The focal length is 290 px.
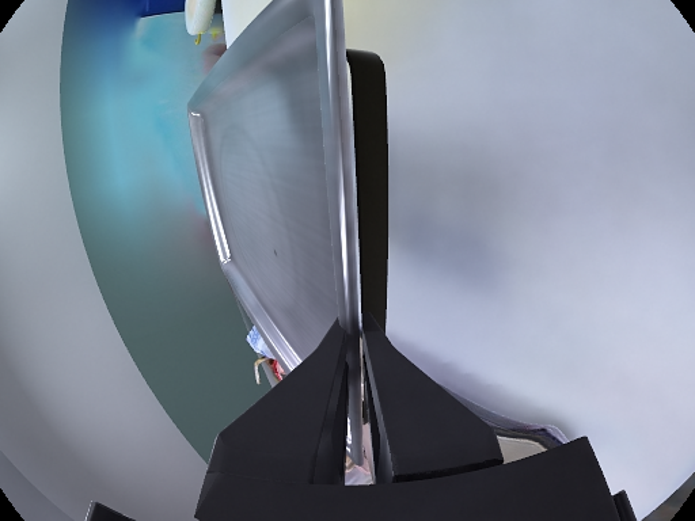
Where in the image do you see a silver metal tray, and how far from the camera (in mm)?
(278, 243), 177 mm

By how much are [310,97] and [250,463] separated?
0.109 m

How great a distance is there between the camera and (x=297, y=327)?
20.7 centimetres

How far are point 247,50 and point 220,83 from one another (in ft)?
0.226

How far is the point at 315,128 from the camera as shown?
0.321 ft

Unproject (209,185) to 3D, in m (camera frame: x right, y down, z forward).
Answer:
(-0.179, -0.098, 0.335)

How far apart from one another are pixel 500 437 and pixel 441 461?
0.258 meters

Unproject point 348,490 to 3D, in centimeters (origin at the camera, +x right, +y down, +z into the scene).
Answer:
(0.0, 3.4, 3.3)

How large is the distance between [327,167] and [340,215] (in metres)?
0.012

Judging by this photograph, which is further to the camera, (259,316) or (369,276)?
(259,316)

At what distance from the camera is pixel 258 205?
0.189 meters

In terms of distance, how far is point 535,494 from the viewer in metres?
0.027

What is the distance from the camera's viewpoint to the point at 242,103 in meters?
0.157

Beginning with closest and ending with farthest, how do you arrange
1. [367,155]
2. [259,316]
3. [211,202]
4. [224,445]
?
[224,445] < [367,155] < [259,316] < [211,202]

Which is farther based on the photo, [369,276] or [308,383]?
[369,276]

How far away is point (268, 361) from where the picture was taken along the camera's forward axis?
67.5 centimetres

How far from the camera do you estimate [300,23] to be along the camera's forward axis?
6.1 centimetres

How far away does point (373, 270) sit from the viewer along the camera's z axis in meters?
0.109
